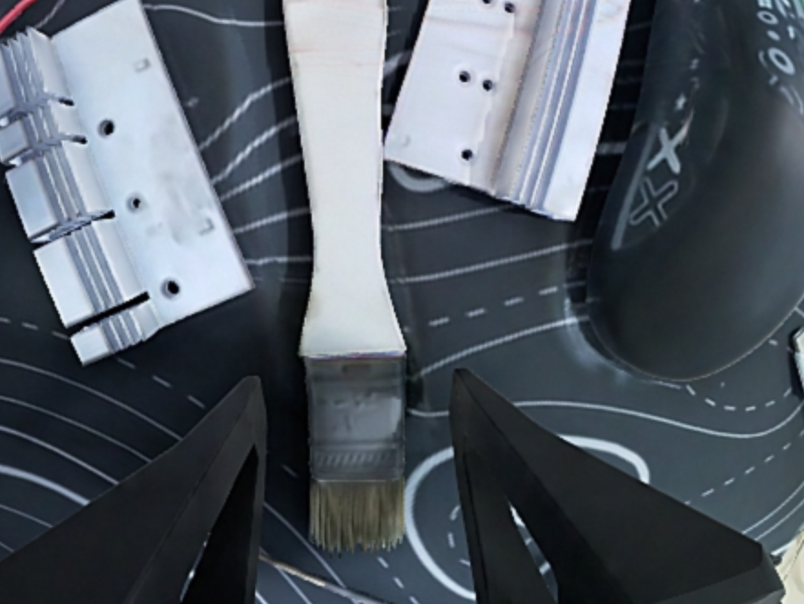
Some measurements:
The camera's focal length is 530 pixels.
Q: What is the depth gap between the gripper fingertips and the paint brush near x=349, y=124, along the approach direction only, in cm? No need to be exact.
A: 2
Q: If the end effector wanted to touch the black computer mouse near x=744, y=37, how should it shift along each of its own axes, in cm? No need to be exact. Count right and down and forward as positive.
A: 8, -8, 1
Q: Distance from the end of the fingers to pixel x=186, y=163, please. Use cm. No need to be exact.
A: 6
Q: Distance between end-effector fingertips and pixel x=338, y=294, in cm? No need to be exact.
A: 2
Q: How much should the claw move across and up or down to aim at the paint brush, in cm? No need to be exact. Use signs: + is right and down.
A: 0, -5
